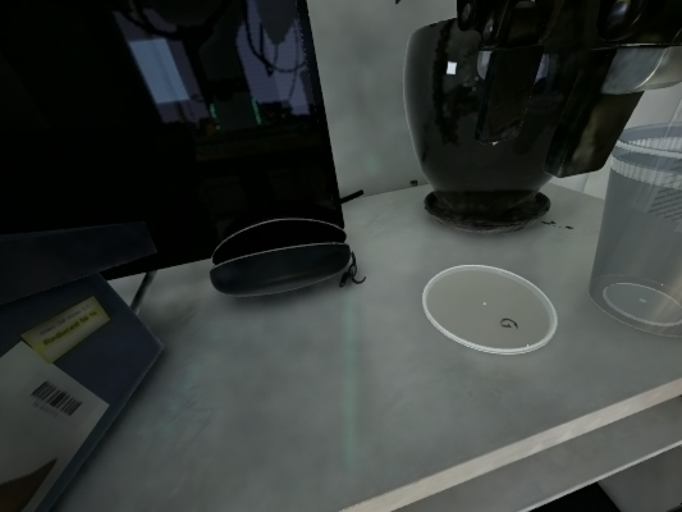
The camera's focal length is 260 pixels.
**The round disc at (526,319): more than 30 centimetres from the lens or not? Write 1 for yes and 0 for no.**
0

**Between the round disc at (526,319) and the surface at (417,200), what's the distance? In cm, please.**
30.8 centimetres

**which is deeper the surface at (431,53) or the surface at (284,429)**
the surface at (431,53)

